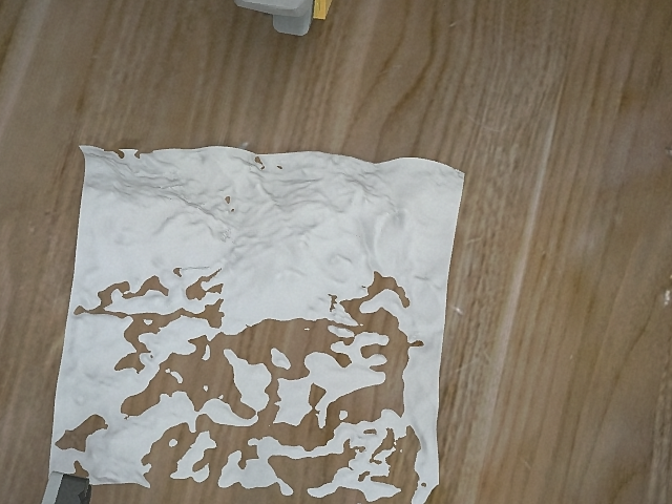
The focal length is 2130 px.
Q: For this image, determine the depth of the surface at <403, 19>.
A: Around 45.5 inches.
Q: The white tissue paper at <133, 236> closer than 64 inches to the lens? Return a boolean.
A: True
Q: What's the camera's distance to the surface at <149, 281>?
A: Around 42.6 inches.
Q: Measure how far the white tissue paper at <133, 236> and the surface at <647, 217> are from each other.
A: Around 10.4 inches.
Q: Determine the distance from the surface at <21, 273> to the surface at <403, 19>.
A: Around 9.8 inches.
